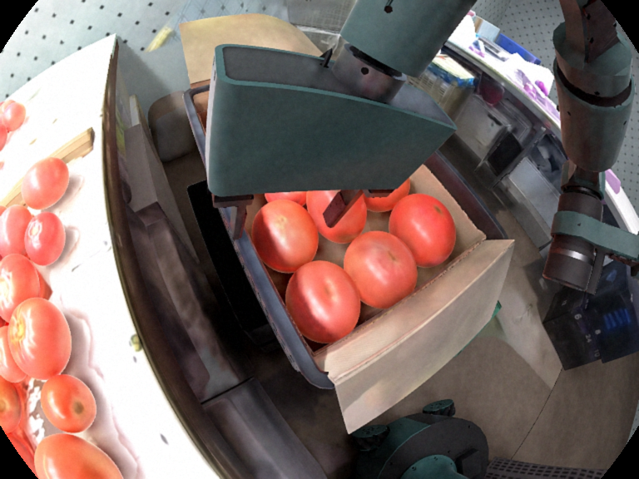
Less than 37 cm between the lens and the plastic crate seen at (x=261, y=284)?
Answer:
yes
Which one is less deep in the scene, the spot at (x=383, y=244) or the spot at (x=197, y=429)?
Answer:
spot at (x=197, y=429)
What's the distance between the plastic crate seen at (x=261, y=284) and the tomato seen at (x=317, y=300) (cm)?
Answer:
7.0
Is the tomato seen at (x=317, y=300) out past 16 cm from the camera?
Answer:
yes
